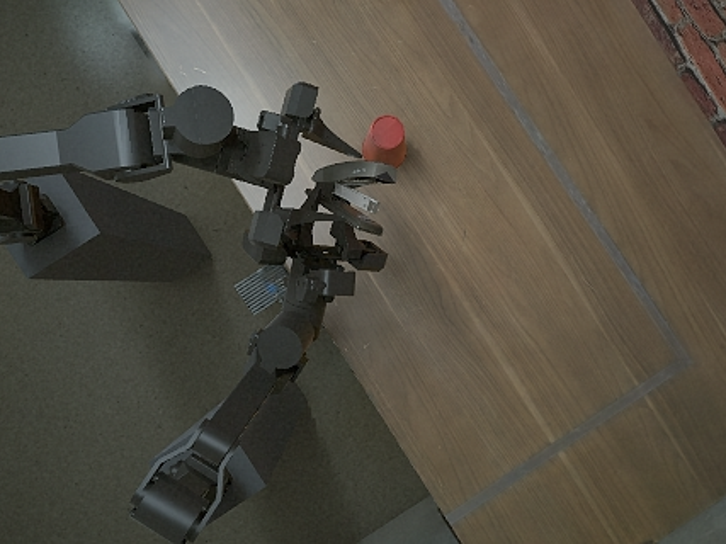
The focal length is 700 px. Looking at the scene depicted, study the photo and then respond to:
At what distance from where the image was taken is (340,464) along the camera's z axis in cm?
202.0

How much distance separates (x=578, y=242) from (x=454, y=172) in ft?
0.79

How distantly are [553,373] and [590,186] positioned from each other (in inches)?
12.67

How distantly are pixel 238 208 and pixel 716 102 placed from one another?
1310 millimetres

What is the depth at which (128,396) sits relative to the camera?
202.4 centimetres

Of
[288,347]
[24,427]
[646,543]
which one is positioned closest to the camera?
[288,347]

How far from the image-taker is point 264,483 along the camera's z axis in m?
1.16

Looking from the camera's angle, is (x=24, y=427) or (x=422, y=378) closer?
(x=422, y=378)

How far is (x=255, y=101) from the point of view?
46.03 inches

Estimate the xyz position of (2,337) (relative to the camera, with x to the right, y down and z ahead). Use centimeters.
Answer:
(-102.7, 18.7, 202.7)

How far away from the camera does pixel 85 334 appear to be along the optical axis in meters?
2.03

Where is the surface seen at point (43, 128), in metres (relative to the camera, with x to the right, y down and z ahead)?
(-0.918, -0.413, 2.039)

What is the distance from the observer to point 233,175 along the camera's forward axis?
0.77m

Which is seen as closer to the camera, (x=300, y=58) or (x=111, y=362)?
(x=300, y=58)

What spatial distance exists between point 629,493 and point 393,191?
64.4 centimetres

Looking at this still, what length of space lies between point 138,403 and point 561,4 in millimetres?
1541

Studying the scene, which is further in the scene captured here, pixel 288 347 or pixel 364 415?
pixel 364 415

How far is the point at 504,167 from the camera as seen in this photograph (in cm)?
116.7

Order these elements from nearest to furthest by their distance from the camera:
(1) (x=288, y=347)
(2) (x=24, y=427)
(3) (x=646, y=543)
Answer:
(1) (x=288, y=347), (3) (x=646, y=543), (2) (x=24, y=427)

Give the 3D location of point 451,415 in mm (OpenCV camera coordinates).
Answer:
(148, 240, 1159)

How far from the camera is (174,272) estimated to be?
191.7 centimetres

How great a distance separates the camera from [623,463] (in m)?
1.16

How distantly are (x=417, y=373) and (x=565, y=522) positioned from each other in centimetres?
35.2
